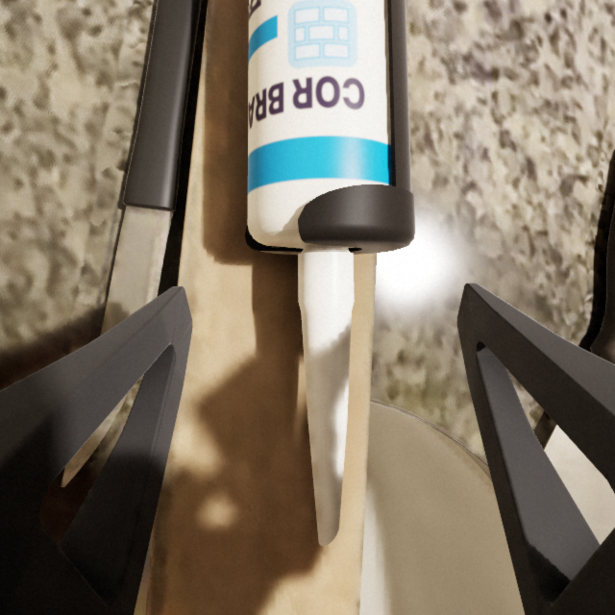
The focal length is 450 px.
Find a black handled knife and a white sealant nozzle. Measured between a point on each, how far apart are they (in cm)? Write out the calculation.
Black handled knife: at (133, 283), depth ≈ 16.4 cm
White sealant nozzle: at (325, 395), depth ≈ 12.6 cm
Difference across the image ≈ 7.5 cm
Depth difference = 16.4 − 12.6 = 3.8 cm
Total distance = √(difference across the image² + depth difference²) = √(7.5² + 3.8²) = 8.4 cm
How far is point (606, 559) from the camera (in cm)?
6.1
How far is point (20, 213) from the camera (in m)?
0.164
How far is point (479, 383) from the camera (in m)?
0.103
